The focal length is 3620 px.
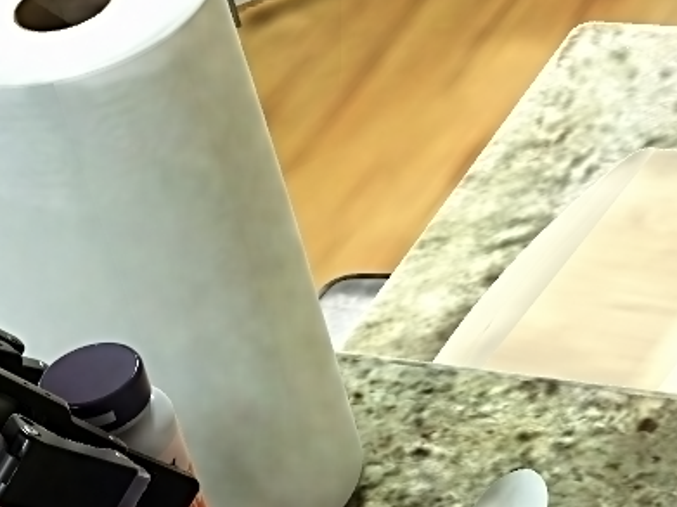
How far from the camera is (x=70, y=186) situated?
1.580 meters

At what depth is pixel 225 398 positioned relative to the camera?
1.651m

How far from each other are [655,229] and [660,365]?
4.97 inches

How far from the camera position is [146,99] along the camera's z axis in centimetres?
156.4

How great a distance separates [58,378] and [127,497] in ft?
0.184

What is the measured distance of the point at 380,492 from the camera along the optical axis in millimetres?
1727

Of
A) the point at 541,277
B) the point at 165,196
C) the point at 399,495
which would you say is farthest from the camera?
the point at 541,277

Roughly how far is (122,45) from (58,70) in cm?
3.0

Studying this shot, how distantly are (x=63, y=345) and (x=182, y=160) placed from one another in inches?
4.43

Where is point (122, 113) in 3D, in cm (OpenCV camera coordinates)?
(-9.4, -6.1, 156.3)

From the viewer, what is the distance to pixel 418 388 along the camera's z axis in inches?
70.35

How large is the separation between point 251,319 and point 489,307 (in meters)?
0.372

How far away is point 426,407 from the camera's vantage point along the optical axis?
177.3 centimetres

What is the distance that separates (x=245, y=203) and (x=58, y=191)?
0.292ft

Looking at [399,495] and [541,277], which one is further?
[541,277]

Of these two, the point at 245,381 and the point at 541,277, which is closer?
the point at 245,381

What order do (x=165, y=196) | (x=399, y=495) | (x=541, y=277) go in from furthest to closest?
(x=541, y=277)
(x=399, y=495)
(x=165, y=196)

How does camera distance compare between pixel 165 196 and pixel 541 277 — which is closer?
pixel 165 196

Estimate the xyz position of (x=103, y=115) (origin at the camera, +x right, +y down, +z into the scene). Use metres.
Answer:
(-0.102, -0.060, 1.561)

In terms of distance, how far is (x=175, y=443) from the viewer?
1.331m

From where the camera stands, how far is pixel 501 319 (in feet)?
6.496

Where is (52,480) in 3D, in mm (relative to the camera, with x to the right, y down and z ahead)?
(-99, 78, 1250)

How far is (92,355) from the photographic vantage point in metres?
1.331
